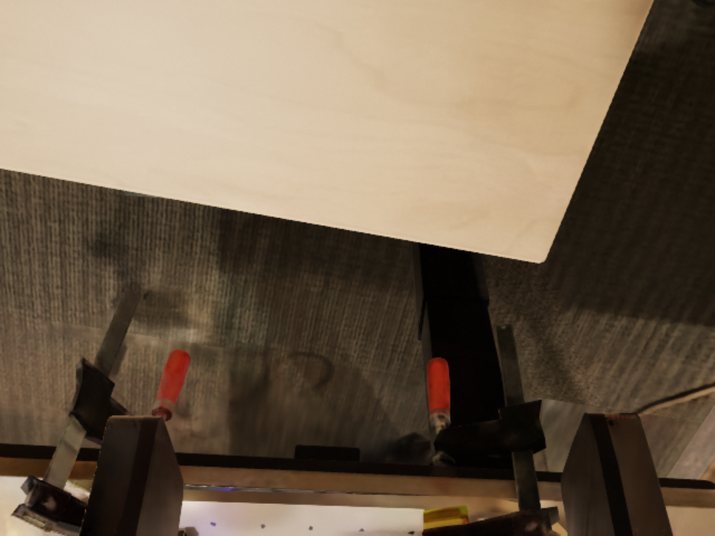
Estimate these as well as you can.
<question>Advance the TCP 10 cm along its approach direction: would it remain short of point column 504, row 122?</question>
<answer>Yes.</answer>
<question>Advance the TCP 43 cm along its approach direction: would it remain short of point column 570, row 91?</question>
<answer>No.</answer>
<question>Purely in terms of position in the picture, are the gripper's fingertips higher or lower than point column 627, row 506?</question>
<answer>In the picture, the gripper's fingertips appear higher than point column 627, row 506.</answer>
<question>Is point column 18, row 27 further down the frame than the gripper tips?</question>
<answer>No.</answer>
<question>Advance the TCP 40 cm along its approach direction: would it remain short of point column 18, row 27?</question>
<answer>No.</answer>
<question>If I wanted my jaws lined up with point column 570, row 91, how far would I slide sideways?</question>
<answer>Compared with the fingertips, point column 570, row 91 sits off to the side by 10.1 cm right.</answer>
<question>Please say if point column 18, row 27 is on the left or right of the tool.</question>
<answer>To grasp point column 18, row 27, the jaws have to slide left.</answer>
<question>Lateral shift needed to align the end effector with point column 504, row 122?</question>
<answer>The TCP must translate sideways to align with point column 504, row 122, by 7.1 cm right.</answer>
